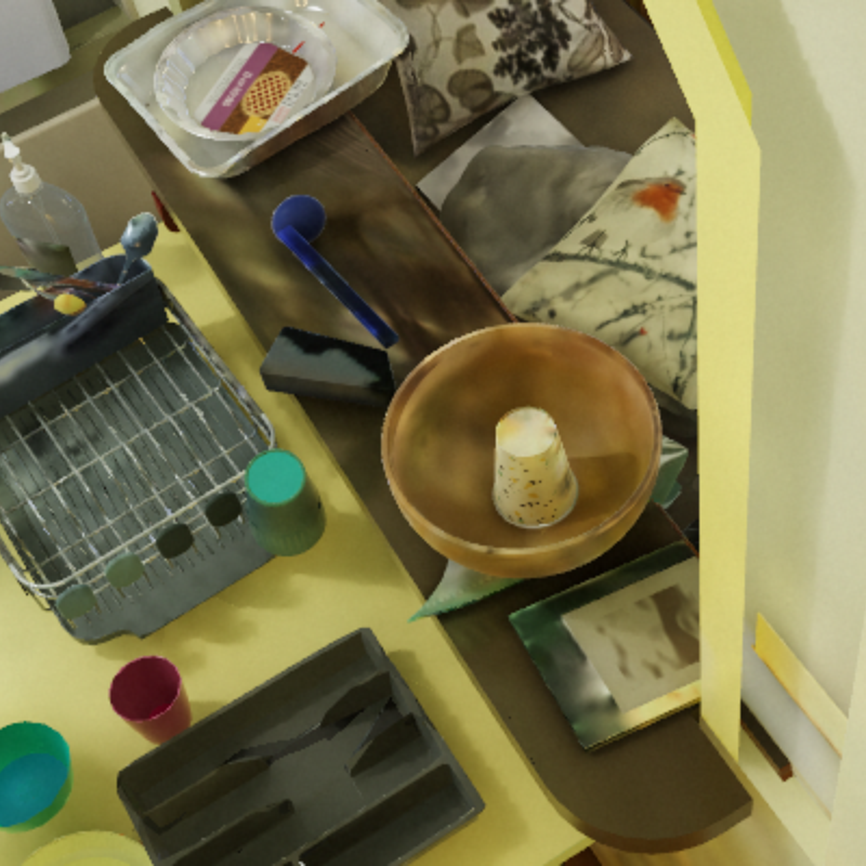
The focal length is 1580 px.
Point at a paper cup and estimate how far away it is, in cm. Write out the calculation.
Location: (538, 490)
Opposite edges: (495, 467), (568, 467)
Apparent size = 568 - 495 = 73 px
True size ~ 7.4 cm
Distance = focal length * true size / apparent size = 1580 * 7.4 / 73 = 160.2 cm
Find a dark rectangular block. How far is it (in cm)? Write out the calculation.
Location: (306, 371)
Opposite edges: (266, 357), (393, 376)
Apparent size = sqrt((393 - 266)**2 + (376 - 357)**2) = 128 px
True size ~ 14.6 cm
Distance = focal length * true size / apparent size = 1580 * 14.6 / 128 = 180.2 cm
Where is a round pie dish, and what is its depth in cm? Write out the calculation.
Location: (237, 87)
Opposite edges: (164, 111), (322, 32)
Apparent size = sqrt((322 - 164)**2 + (111 - 32)**2) = 177 px
True size ~ 22.6 cm
Distance = focal length * true size / apparent size = 1580 * 22.6 / 177 = 201.7 cm
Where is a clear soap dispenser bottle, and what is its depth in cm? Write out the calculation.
Location: (31, 215)
Opposite edges: (6, 224), (62, 190)
Apparent size = sqrt((62 - 6)**2 + (224 - 190)**2) = 66 px
True size ~ 8.4 cm
Distance = focal length * true size / apparent size = 1580 * 8.4 / 66 = 201.1 cm
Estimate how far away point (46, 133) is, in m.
2.42
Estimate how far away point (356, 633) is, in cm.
170.6
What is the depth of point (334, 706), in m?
1.67
